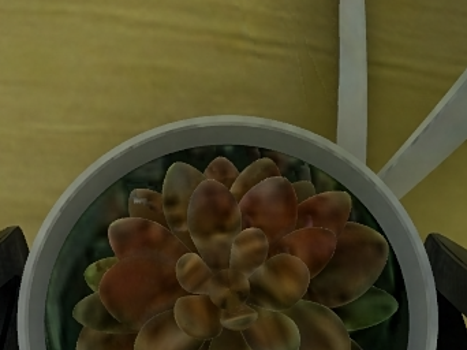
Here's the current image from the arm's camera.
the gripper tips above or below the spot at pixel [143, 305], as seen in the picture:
above
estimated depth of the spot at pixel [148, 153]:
110 mm
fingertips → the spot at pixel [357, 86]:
114 mm
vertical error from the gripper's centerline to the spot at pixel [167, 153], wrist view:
up 12 mm
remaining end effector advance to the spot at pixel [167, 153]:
26 mm
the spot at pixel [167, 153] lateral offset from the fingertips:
left 14 mm
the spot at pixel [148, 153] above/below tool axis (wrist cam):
up 16 mm
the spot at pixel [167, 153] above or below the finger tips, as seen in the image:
above
